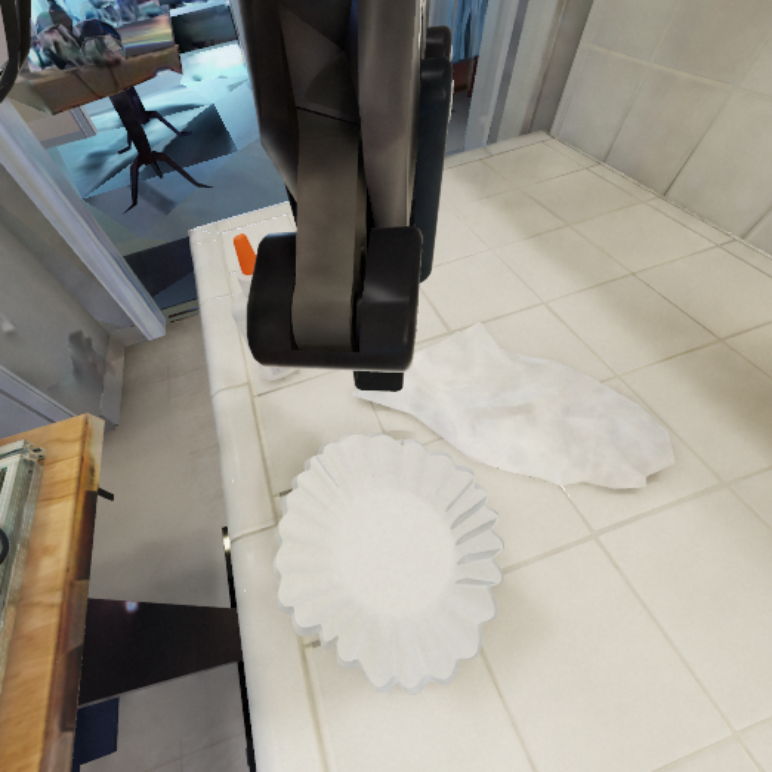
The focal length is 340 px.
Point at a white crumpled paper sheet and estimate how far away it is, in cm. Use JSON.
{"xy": [608, 428], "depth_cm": 27.7}
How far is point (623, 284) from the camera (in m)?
0.370
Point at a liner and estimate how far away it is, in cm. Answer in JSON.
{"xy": [354, 570], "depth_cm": 24.3}
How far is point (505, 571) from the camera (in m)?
0.239
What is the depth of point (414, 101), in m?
0.058
